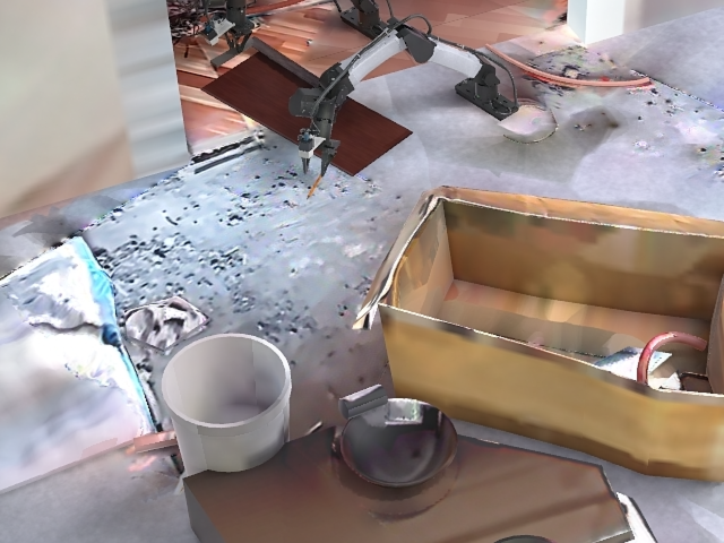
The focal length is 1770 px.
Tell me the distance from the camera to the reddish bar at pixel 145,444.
4.1 m

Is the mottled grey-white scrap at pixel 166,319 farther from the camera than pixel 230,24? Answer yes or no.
no

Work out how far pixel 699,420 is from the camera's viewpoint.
3.8 m

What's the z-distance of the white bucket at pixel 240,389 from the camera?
4.0 m

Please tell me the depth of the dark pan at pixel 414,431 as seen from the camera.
3.9 m

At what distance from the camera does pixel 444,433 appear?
3.9 m

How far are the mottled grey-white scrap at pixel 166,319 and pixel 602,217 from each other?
1.1 m

